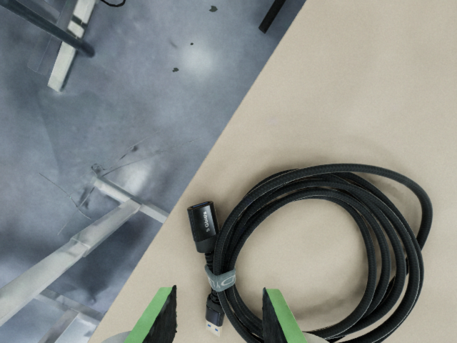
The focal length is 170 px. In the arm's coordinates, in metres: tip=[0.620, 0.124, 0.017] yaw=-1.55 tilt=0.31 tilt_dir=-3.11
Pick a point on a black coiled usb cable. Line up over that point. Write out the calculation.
Black coiled usb cable: at (218, 305)
Going straight down, the gripper lands at: (220, 281)
Error right in the image: about -0.001 m
Error up in the image: about -0.024 m
Image right, in the arm's axes = (cos(yaw), sin(yaw)) = (cos(-1.55), sin(-1.55)) = (0.021, -1.000)
Image up, in the arm's axes = (-sin(yaw), cos(yaw)) = (1.000, 0.021)
Move = error right * image right + error up * image up = -0.001 * (0.021, -1.000) + (-0.024) * (1.000, 0.021) = (-0.024, 0.000) m
Goal = tip + move = (0.620, 0.124) + (-0.024, 0.000) = (0.596, 0.124) m
Length of the move = sqrt((-0.024)^2 + 0.000^2) = 0.024 m
Lined up before moving (within 0.02 m)? 0.024 >= 0.02, so no
